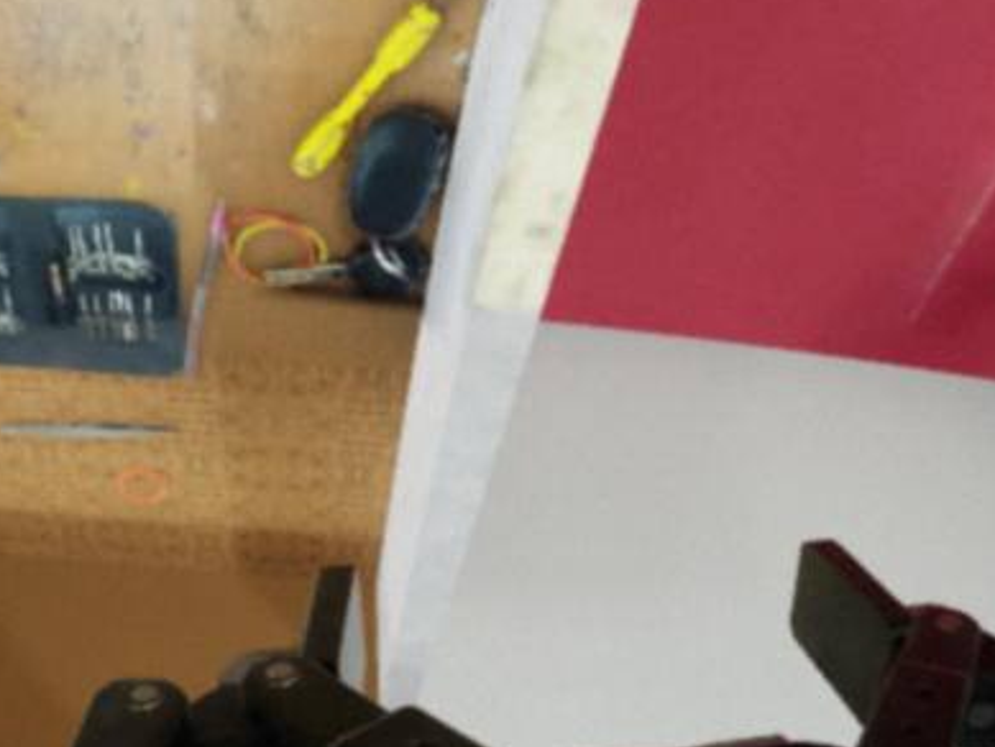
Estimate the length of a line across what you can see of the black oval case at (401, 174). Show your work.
Physical size ≈ 3.7 cm
Edge pixels: (353, 163), (439, 184)
Size in the image = √((439 − 353)² + (184 − 163)²) = 89 px
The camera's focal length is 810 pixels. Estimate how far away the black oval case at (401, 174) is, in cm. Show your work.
Depth = focal length × physical size ÷ size in the image = 810 × 3.7 ÷ 89 = 33.7 cm
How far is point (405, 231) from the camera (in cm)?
34.3
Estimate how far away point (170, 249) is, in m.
0.347
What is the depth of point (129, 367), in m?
0.401
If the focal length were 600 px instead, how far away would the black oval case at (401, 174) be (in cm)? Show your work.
Depth = focal length × physical size ÷ size in the image = 600 × 3.7 ÷ 89 = 24.9 cm
